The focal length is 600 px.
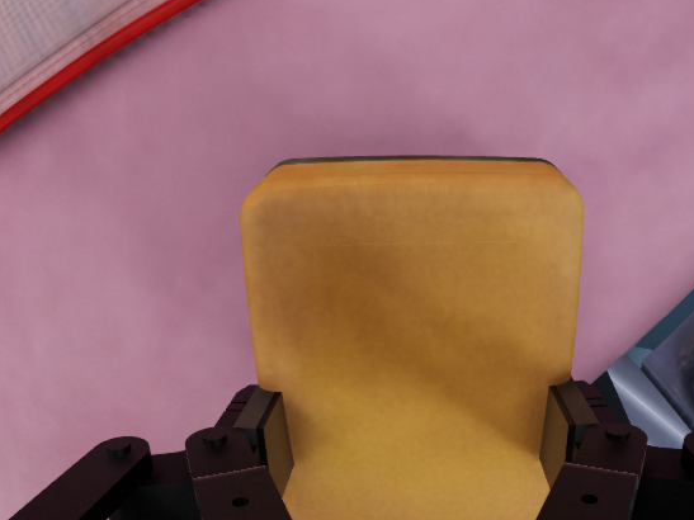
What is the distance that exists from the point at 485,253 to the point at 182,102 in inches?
5.07

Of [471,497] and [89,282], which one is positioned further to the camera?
[89,282]

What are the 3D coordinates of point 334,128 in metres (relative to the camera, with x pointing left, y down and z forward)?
(0.005, -0.043, 0.196)

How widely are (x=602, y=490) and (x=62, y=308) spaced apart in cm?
22.7

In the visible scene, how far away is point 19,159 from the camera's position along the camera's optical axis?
0.213 meters

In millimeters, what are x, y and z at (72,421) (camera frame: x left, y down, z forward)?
(135, 77, 266)

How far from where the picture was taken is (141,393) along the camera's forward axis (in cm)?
25.3

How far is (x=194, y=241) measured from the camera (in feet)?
0.719

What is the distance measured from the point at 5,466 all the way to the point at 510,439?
0.946 feet

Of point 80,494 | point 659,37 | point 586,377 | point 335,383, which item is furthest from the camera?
point 586,377

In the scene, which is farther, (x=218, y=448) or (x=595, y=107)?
(x=595, y=107)

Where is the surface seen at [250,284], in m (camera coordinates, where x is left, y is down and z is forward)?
(0.020, 0.005, 0.126)

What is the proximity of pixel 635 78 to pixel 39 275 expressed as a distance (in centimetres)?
24.1

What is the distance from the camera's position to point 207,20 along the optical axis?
0.186m

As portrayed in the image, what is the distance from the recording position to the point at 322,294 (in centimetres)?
12.4

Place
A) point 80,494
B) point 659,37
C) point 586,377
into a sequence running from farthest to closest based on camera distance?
point 586,377, point 659,37, point 80,494

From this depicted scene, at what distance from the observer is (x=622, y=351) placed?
8.61 inches

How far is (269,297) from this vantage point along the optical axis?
12.5cm

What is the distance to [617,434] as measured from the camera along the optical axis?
99 mm

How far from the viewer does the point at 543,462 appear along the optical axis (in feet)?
0.433

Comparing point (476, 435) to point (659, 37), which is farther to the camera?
point (659, 37)

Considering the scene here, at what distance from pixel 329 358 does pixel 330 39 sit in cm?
10.7

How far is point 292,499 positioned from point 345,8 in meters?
0.146
